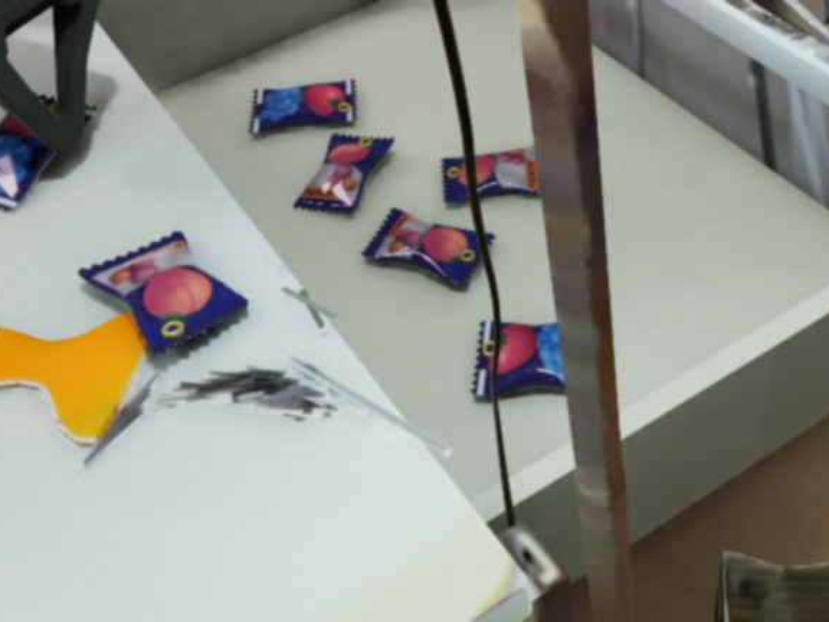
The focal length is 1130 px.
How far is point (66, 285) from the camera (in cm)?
42.0
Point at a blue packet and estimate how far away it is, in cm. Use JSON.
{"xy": [157, 303], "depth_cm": 38.9}
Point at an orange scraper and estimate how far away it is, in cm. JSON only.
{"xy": [98, 372], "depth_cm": 38.4}
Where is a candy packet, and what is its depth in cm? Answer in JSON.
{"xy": [330, 110], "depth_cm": 62.1}
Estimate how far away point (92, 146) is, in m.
0.478
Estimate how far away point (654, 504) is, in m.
0.428
